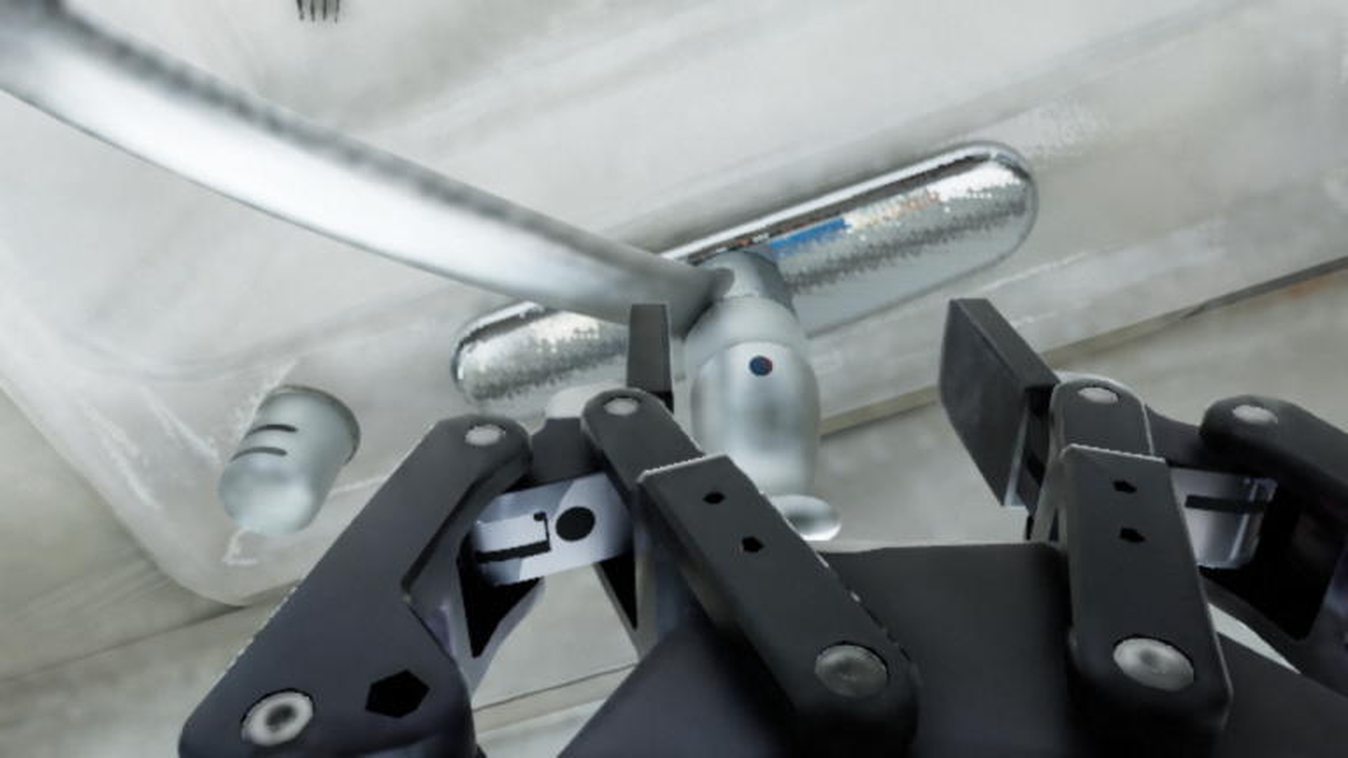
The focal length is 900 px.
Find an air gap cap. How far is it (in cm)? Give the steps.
Pixel: (295, 465)
Edges: (251, 531), (327, 393)
Apparent size = √((327 − 251)² + (531 − 393)²) = 158 px
Real size ≈ 6.7 cm
Distance = focal length × real size ÷ apparent size = 900 × 6.7 ÷ 158 = 38.2 cm
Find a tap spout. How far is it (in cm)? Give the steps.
Pixel: (397, 206)
Edges: (328, 236), (367, 142)
Apparent size = √((367 − 328)² + (236 − 142)²) = 102 px
Real size ≈ 2.6 cm
Distance = focal length × real size ÷ apparent size = 900 × 2.6 ÷ 102 = 22.9 cm
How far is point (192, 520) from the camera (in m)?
0.427
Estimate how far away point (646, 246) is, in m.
0.374
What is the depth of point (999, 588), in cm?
9.5
